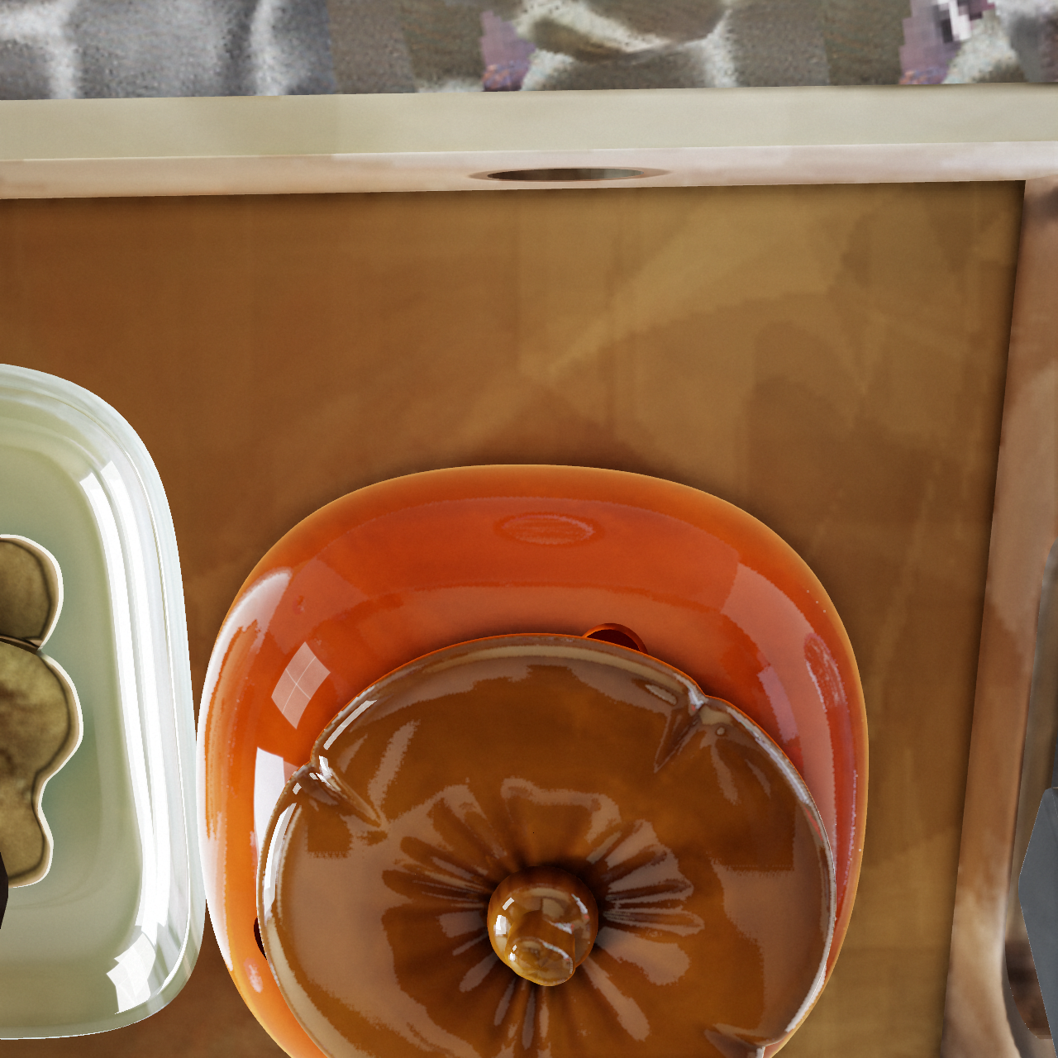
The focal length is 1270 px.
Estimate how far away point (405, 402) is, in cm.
19.0
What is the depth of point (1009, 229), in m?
0.184
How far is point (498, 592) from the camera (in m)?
0.147
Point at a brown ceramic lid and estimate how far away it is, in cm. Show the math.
Pixel: (586, 795)
Opposite edges: (261, 845), (829, 845)
Size in pixels = 829 − 261 = 568 px
Real size ≈ 6.4 cm
Depth = focal length × real size / size in pixels = 1270 × 6.4 / 568 = 14.3 cm
